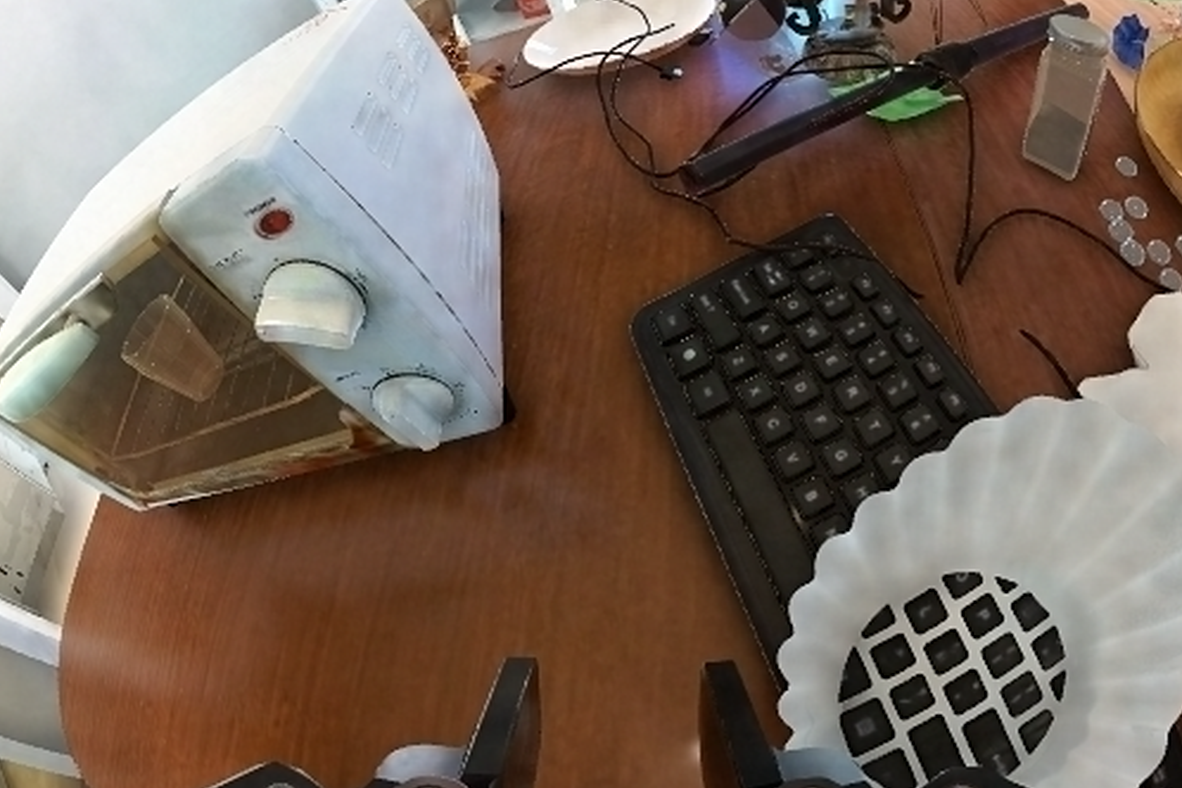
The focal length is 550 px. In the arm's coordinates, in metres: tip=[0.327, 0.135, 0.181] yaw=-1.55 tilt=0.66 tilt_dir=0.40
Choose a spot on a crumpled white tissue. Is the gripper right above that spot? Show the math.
Crumpled white tissue: pixel (1173, 399)
Where the gripper would land: (709, 688)
Gap right in the image ≈ 0.242 m
Gap up in the image ≈ 0.075 m
Image right, in the arm's axes = (cos(yaw), sin(yaw)) = (cos(-1.55), sin(-1.55)) = (0.021, -1.000)
Image up, in the arm's axes = (-sin(yaw), cos(yaw)) = (1.000, 0.021)
Move = gap right × image right + gap up × image up = 0.242 × (0.021, -1.000) + 0.075 × (1.000, 0.021) = (0.080, -0.240) m
Goal = tip + move = (0.327, 0.135) + (0.080, -0.240) = (0.407, -0.105) m
Length of the move = √(0.080² + (-0.240)²) = 0.253 m
Lined up (within 0.02 m)? 0.253 ≥ 0.02, so no
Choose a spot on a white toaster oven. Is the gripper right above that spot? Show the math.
White toaster oven: pixel (392, 326)
Where the gripper would land: (709, 688)
Gap right in the image ≈ -0.099 m
Gap up in the image ≈ 0.126 m
Image right, in the arm's axes = (cos(yaw), sin(yaw)) = (cos(-1.55), sin(-1.55)) = (0.021, -1.000)
Image up, in the arm's axes = (-sin(yaw), cos(yaw)) = (1.000, 0.021)
Move = gap right × image right + gap up × image up = -0.099 × (0.021, -1.000) + 0.126 × (1.000, 0.021) = (0.124, 0.102) m
Goal = tip + move = (0.327, 0.135) + (0.124, 0.102) = (0.451, 0.237) m
Length of the move = √(0.124² + 0.102²) = 0.161 m
Lined up (within 0.02 m)? 0.161 ≥ 0.02, so no
